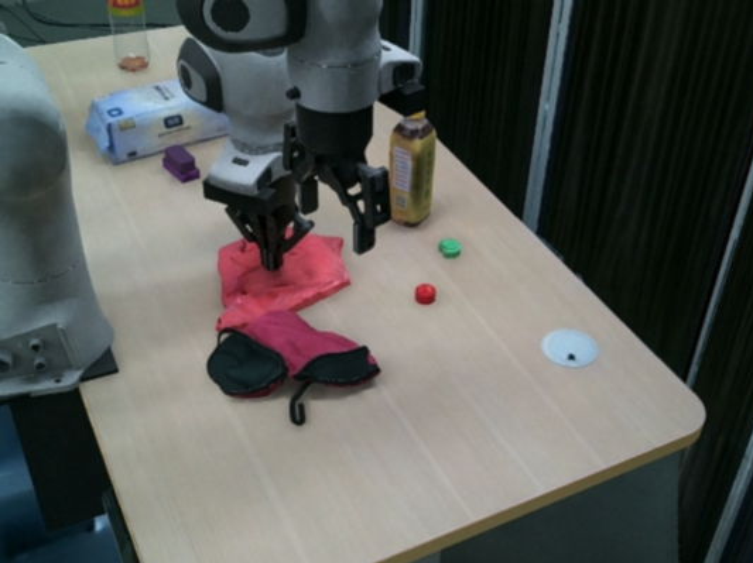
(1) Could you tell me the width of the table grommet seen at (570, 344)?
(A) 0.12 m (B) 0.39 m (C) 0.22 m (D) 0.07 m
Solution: D
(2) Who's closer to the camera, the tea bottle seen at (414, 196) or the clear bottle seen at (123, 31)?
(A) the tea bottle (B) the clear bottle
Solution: A
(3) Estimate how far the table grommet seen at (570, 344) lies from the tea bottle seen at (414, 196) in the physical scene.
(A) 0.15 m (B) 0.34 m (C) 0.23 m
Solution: B
